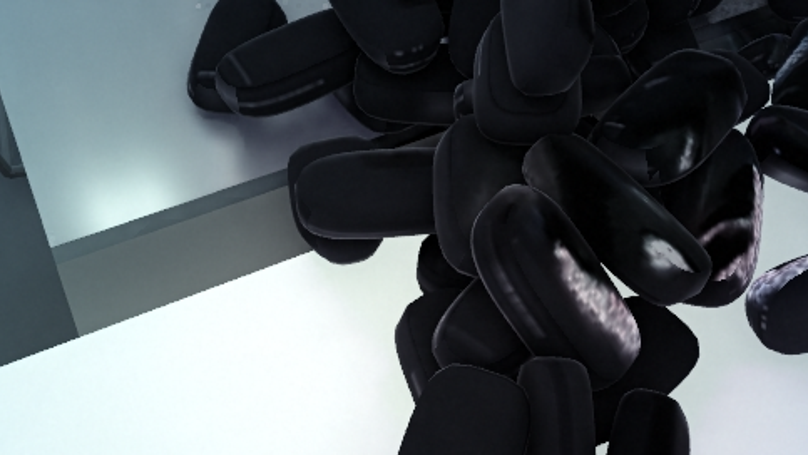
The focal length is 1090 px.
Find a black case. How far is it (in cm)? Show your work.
Pixel: (648, 266)
Edge pixels: (538, 140), (694, 296)
Apparent size = √((694 − 538)² + (296 − 140)²) = 221 px
True size ≈ 15.7 cm
Depth = focal length × true size / apparent size = 1090 × 15.7 / 221 = 77.4 cm
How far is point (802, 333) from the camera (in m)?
0.821
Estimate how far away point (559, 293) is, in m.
0.724
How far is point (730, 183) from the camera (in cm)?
83.3
